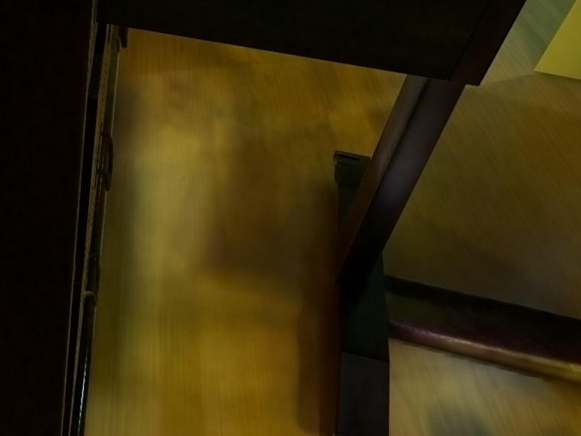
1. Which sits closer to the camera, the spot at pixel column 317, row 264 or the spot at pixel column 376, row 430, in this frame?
Pretty sure it's the spot at pixel column 376, row 430.
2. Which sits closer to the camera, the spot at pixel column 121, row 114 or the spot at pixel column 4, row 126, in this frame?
Pretty sure it's the spot at pixel column 4, row 126.
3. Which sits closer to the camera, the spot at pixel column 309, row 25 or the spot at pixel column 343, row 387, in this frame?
Pretty sure it's the spot at pixel column 309, row 25.
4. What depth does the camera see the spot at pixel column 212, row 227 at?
120.7cm or so.
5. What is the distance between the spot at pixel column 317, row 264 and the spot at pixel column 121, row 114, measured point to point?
Straight line: 53.8cm.
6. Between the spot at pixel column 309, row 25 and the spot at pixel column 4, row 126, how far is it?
Around 16.2cm, point to point.
